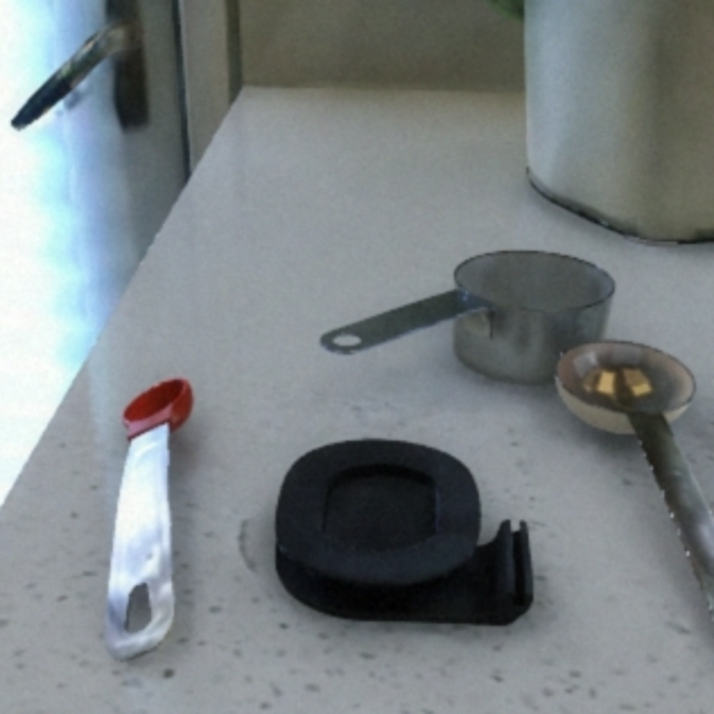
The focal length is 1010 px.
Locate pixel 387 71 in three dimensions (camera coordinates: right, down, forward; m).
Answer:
(0.022, -0.209, 0.766)

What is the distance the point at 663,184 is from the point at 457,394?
7.11 inches

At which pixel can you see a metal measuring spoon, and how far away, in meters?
(660, 389), 0.332 meters

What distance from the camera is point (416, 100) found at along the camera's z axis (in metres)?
0.742

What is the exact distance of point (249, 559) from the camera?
0.857 feet

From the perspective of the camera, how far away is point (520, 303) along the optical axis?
0.392m

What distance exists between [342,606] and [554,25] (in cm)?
34.4

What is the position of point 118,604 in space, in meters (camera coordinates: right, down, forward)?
(-0.057, 0.059, 0.238)

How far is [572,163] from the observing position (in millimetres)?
505

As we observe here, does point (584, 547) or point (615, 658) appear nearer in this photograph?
point (615, 658)

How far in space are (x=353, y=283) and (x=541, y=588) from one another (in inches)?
8.12

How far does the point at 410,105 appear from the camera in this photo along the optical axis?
729 mm

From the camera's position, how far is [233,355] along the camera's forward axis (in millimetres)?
369

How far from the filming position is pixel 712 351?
0.379 metres

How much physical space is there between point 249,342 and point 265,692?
18.0cm

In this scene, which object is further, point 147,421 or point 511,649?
point 147,421

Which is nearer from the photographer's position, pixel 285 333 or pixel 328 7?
pixel 285 333

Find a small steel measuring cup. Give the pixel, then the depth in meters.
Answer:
[561,299], 0.386 meters

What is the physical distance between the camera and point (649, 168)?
1.515 feet
